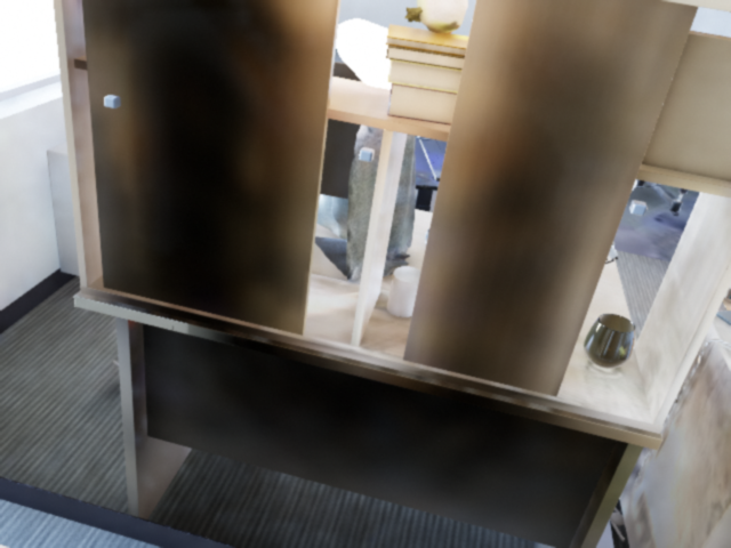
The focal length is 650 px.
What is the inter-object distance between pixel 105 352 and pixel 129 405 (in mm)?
929

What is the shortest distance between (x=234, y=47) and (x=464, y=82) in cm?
38.6

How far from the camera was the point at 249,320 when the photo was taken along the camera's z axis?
53.09 inches

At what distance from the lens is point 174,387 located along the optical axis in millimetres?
1567

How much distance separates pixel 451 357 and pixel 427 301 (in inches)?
5.22

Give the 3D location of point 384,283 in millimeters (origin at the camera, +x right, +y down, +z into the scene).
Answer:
(46, 24, 1602)

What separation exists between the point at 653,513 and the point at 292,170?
1.376 metres

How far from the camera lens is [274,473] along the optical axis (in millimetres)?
2001

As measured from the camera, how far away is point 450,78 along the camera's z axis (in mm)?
1086

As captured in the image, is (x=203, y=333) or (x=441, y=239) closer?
(x=441, y=239)

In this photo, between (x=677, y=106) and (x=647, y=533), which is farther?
(x=647, y=533)

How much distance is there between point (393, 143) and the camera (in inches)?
45.13

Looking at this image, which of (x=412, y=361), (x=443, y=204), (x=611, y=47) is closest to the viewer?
(x=611, y=47)

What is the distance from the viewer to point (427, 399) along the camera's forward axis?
1.417m

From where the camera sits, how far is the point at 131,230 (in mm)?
1306

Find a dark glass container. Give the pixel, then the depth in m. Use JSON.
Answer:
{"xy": [607, 336], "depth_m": 1.330}

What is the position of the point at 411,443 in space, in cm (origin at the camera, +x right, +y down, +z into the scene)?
(10.5, 38.6, 148.6)

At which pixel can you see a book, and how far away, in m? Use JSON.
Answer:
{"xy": [432, 39], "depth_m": 1.090}

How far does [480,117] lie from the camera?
1056 mm
